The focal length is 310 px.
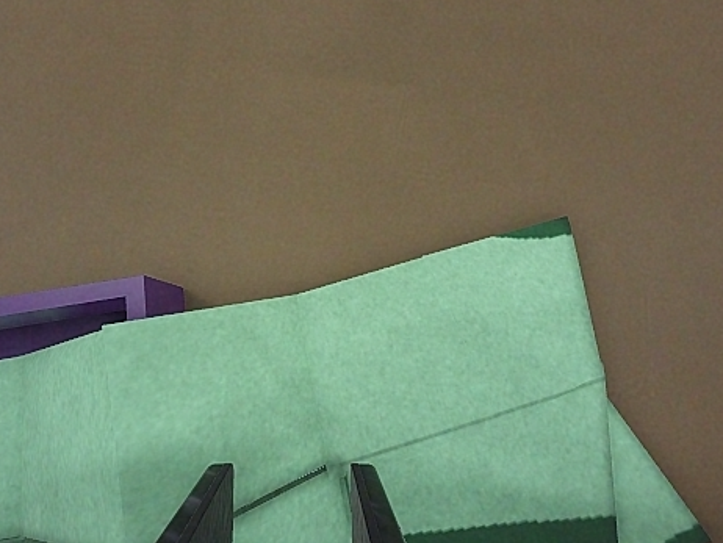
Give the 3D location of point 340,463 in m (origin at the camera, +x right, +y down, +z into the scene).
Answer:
(-0.013, 0.086, 0.136)

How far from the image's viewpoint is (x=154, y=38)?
0.177 m

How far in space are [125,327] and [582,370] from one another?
0.202 meters

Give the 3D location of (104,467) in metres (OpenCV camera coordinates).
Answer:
(-0.096, 0.071, 0.095)

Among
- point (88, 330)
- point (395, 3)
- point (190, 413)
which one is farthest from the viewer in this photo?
point (395, 3)

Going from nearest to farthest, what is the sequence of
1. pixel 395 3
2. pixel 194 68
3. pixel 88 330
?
pixel 88 330
pixel 194 68
pixel 395 3

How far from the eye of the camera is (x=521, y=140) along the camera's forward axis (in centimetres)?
20.1

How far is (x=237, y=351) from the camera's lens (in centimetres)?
12.4

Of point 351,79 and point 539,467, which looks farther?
point 351,79

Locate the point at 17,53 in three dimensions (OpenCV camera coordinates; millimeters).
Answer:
(-222, -140, 160)

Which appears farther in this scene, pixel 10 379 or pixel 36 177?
pixel 36 177

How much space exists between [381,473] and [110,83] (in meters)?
0.267

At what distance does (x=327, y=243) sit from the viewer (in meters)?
0.170

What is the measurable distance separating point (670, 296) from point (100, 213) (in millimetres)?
316

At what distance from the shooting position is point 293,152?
0.177 metres

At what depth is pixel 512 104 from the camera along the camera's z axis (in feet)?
0.673

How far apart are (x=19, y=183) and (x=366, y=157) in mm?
205

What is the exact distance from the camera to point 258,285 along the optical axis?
0.159 meters

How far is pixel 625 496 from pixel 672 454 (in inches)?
1.51

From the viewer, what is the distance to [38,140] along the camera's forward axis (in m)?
0.153

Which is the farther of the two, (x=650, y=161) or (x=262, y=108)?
(x=650, y=161)

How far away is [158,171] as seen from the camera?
0.162 meters

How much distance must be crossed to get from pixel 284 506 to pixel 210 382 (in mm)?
61
